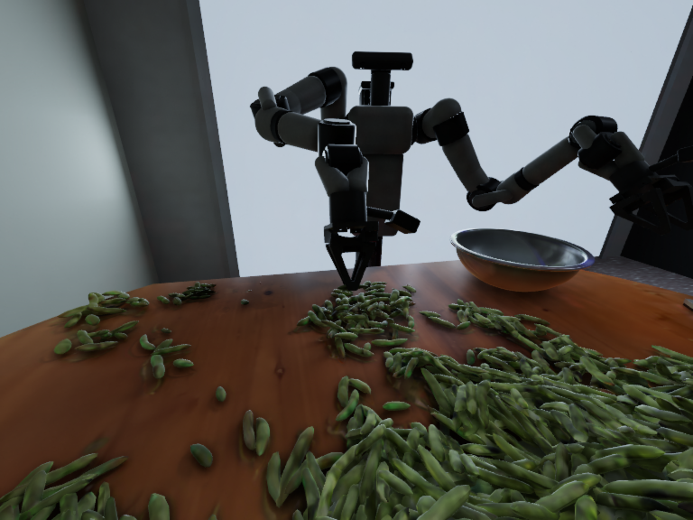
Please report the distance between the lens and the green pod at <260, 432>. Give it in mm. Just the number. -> 250
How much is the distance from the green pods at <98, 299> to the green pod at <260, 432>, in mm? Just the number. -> 403
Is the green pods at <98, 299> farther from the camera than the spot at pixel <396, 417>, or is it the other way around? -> green pods at <98, 299>
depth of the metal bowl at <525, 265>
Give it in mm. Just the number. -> 449
